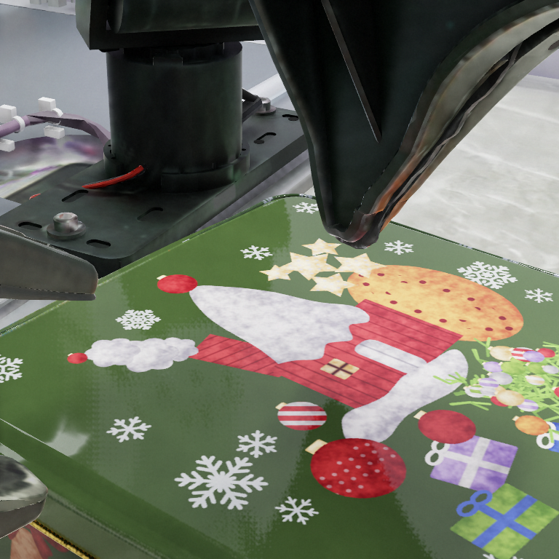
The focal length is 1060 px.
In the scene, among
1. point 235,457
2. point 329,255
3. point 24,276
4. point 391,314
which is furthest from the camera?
point 329,255

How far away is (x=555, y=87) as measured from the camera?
0.693 m

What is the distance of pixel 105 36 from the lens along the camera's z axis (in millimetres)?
452

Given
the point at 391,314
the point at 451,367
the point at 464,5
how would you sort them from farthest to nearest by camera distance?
the point at 391,314 → the point at 451,367 → the point at 464,5

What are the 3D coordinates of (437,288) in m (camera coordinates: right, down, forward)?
(0.048, 0.003, 0.321)

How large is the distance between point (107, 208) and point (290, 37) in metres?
0.222

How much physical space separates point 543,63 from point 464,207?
23.9 cm

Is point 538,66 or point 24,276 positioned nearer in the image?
point 24,276

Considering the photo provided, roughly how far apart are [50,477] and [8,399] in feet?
0.103

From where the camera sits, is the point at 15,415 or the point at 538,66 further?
the point at 538,66

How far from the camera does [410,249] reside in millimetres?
345

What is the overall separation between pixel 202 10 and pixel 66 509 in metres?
0.256

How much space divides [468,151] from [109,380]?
361mm

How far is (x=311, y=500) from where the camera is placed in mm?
233

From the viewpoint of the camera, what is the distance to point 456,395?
0.886 ft

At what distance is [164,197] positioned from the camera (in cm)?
47.6

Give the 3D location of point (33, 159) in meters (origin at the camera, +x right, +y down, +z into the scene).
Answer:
(-0.138, -0.067, 0.591)

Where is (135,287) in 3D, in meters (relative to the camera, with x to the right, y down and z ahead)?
(-0.043, 0.003, 0.317)

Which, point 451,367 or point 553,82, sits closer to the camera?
point 451,367

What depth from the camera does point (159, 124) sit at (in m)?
0.469

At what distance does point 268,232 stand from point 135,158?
0.484ft

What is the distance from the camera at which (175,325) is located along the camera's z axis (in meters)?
0.298

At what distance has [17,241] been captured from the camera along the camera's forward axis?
0.436 feet
